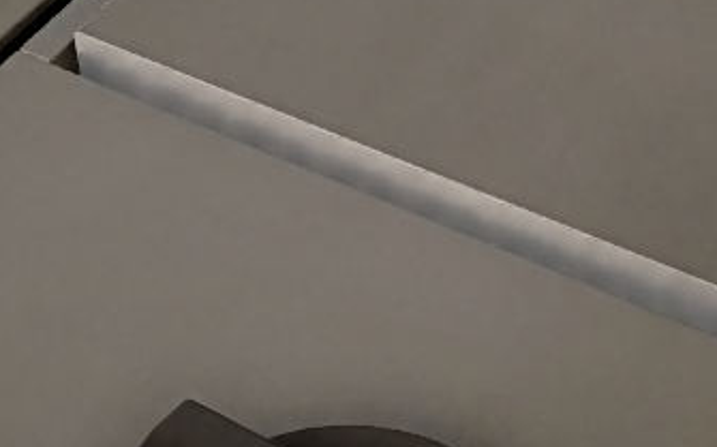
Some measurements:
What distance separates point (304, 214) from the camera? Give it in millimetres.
217 millimetres
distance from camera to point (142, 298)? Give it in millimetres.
208 millimetres
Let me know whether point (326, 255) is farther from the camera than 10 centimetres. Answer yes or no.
yes
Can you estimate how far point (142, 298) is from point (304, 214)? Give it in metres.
0.023 metres
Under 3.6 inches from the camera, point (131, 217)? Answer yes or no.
no
